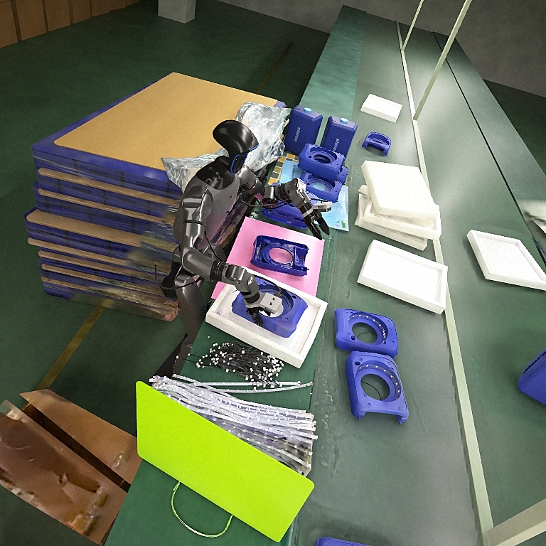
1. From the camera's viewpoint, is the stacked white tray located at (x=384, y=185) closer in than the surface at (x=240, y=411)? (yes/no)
no
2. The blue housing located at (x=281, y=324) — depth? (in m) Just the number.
1.34
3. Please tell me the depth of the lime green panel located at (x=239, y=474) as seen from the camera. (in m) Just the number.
0.85
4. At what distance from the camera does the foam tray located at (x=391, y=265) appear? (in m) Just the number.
1.81
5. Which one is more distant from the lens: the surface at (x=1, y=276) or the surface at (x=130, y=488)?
surface at (x=1, y=276)
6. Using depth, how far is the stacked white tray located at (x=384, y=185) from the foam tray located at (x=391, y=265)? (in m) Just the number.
0.42
